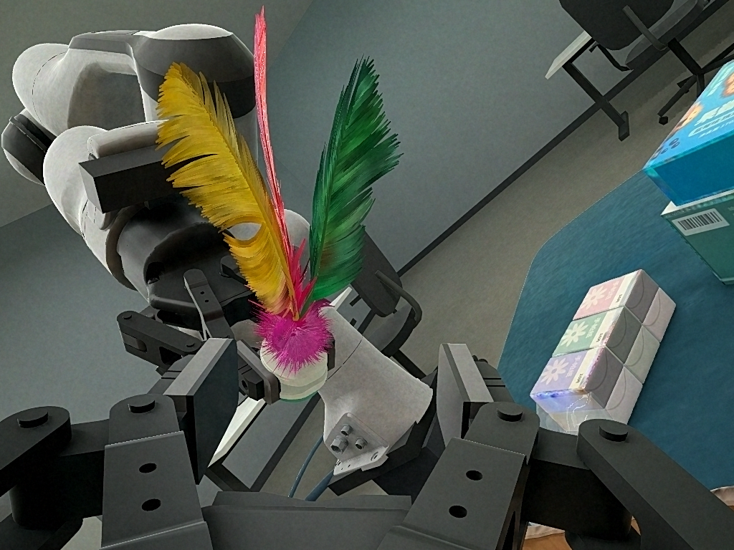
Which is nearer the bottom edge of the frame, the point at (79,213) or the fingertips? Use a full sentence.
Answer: The fingertips are nearer the bottom of the frame than the point at (79,213).
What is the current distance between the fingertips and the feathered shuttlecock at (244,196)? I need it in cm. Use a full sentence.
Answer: Measured at the fingertips, my distance to the feathered shuttlecock at (244,196) is 11.6 centimetres.
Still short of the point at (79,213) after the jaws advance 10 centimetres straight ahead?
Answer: yes
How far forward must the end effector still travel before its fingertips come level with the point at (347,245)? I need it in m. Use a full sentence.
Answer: Projected onto the approach axis, the distance from the fingertips to the point at (347,245) comes to 0.134 metres.
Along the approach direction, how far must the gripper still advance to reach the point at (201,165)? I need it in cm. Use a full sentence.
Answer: Along the gripper's pointing direction, the point at (201,165) lies ahead of the fingertips by 7.7 centimetres.
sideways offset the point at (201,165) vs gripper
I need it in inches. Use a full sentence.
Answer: The lateral move that lines the hand up with the point at (201,165) is 2.3 inches left.
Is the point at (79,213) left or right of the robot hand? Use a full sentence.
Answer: Compared with the jaws, the point at (79,213) is off to the left.
